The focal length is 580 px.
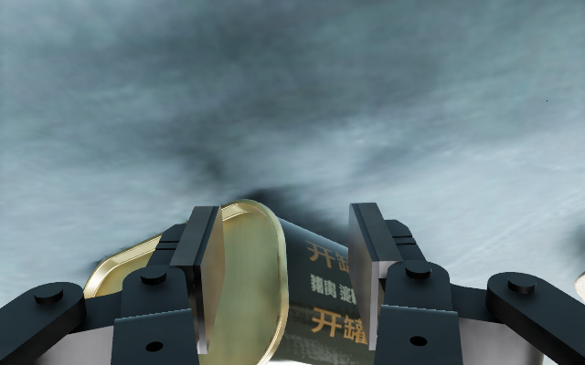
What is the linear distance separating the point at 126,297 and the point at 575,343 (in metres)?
0.077

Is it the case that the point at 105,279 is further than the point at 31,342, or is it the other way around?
the point at 105,279

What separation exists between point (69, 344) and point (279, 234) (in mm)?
67

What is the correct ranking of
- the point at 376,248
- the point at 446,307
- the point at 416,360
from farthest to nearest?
the point at 376,248, the point at 446,307, the point at 416,360

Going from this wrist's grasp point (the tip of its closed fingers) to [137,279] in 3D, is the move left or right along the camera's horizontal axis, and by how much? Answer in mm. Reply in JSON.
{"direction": "left", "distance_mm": 29}

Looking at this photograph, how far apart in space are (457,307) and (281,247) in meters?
0.058

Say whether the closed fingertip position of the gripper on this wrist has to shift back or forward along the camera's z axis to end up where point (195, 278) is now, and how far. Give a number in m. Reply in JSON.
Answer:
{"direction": "back", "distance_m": 0.032}

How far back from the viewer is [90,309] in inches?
4.41

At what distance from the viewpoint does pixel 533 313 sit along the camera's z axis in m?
0.099

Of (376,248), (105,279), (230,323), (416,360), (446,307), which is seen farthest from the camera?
(105,279)

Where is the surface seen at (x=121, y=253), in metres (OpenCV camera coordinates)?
(-0.061, 0.025, 0.206)

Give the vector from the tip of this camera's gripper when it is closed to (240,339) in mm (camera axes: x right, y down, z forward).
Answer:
(-13, 27, 7)

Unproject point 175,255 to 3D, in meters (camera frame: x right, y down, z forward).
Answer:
(-0.025, 0.016, 0.125)

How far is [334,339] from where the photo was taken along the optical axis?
6.60 inches

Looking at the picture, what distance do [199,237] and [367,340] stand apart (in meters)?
0.045

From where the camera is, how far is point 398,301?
10.4 centimetres

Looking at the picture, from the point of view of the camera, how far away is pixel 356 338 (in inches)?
6.91

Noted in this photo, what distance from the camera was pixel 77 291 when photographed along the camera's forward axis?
10.9 centimetres

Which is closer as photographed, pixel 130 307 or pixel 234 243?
pixel 130 307

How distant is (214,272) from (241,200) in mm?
37

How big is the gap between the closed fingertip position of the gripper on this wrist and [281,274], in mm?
8

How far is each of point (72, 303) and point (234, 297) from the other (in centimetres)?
6.8

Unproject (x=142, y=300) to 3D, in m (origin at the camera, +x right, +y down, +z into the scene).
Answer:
(-0.027, 0.022, 0.105)

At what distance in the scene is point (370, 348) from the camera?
5.03 inches

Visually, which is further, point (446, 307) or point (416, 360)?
point (446, 307)

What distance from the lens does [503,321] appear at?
0.344 ft

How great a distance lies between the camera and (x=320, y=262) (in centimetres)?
17.3
